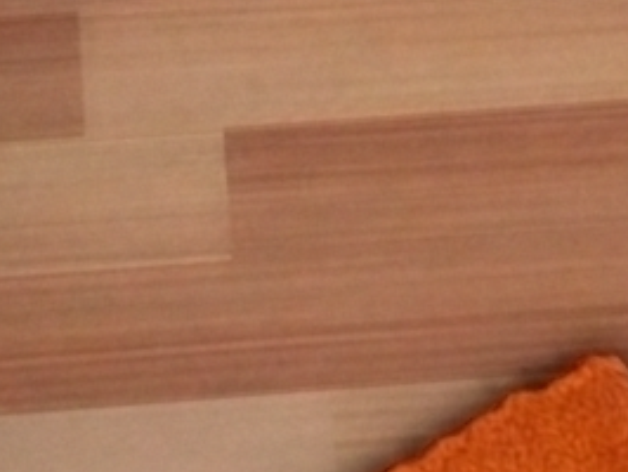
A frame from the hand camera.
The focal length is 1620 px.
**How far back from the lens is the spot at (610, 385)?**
~35.1 cm

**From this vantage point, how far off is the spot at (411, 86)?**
~36.5 cm

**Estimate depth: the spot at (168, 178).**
~36.8 cm

